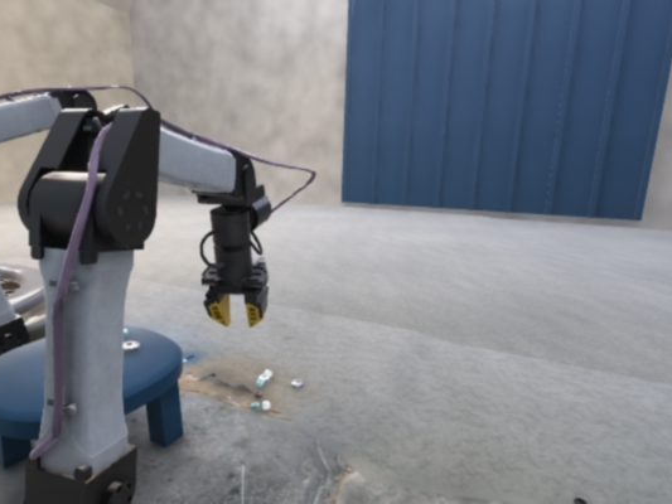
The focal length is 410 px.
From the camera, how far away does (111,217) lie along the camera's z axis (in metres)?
0.315

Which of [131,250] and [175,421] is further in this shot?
[175,421]

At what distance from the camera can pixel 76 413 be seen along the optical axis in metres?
0.333

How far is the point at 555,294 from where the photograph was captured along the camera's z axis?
1479 mm

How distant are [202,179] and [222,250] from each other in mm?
152

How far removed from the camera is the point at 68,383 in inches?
13.03

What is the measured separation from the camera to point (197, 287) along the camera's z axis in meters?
1.349

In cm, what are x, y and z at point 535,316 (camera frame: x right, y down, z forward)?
(58.7, 19.2, 124.5)

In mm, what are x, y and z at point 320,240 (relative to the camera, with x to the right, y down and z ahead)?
(-87, -67, 2284)

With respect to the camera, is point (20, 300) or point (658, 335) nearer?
point (20, 300)

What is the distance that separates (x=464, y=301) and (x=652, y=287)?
0.818m

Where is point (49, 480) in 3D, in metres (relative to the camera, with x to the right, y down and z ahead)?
(-0.246, 0.196, 0.335)

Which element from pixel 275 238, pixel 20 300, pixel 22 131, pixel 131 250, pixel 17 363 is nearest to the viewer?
pixel 131 250

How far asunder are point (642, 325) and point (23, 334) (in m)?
1.504

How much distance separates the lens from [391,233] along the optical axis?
8.436 ft

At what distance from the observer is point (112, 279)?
0.344 meters

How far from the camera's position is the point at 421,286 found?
1.465m

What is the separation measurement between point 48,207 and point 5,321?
47.0 cm

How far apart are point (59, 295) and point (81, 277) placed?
0.067ft

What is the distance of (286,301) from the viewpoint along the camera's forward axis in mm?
1249

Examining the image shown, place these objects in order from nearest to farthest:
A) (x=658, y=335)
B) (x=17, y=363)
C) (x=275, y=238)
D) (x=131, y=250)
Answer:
(x=131, y=250) < (x=17, y=363) < (x=658, y=335) < (x=275, y=238)

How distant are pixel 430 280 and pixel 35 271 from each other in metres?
1.298

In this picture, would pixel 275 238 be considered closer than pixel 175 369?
No
